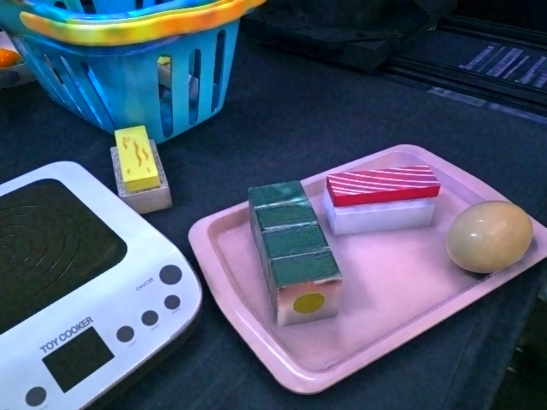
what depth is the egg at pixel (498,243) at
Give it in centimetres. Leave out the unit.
26.8
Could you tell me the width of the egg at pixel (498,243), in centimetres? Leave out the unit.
5.0
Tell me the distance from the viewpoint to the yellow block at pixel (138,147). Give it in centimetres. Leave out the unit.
35.8
